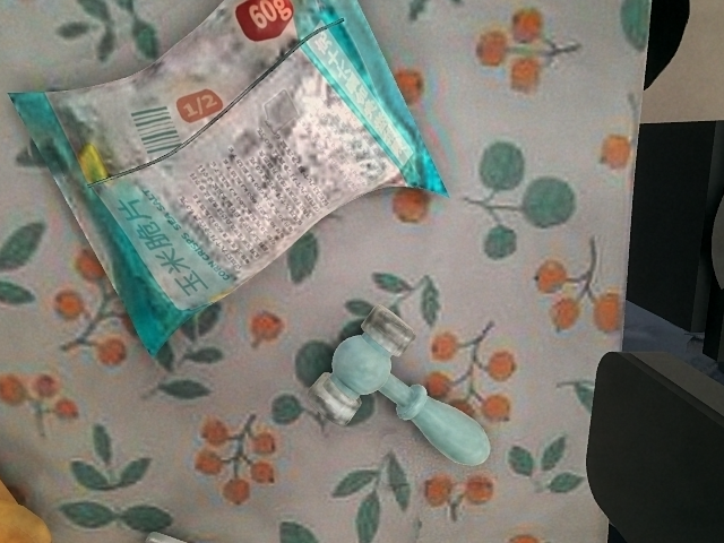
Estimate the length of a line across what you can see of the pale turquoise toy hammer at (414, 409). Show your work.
Real size ≈ 12.5 cm
Endpoints: (337, 347), (481, 463)
Size in the image = sqrt((481 - 337)^2 + (463 - 347)^2) = 185 px
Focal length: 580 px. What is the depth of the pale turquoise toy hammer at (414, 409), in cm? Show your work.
Distance = focal length * real size / size in the image = 580 * 12.5 / 185 = 39.2 cm
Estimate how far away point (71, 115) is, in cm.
33.9
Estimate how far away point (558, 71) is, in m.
0.36
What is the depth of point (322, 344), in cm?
39.6
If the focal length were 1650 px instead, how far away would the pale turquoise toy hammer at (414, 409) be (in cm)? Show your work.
Distance = focal length * real size / size in the image = 1650 * 12.5 / 185 = 111.5 cm
